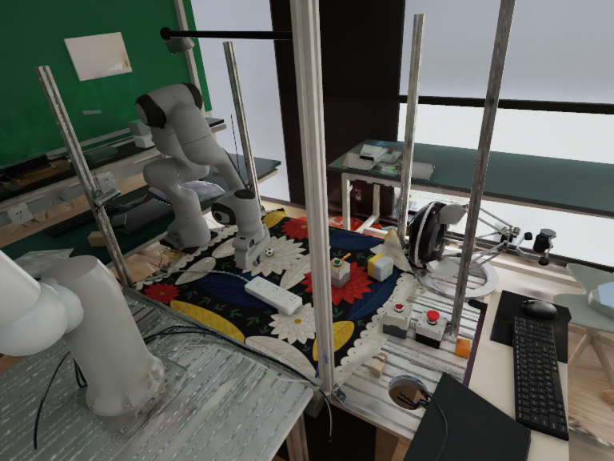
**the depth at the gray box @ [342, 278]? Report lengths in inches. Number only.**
51.5

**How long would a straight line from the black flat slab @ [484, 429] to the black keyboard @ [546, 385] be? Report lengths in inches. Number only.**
8.9

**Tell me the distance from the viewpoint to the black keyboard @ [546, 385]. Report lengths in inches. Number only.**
35.8

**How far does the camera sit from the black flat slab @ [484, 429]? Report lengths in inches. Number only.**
32.5

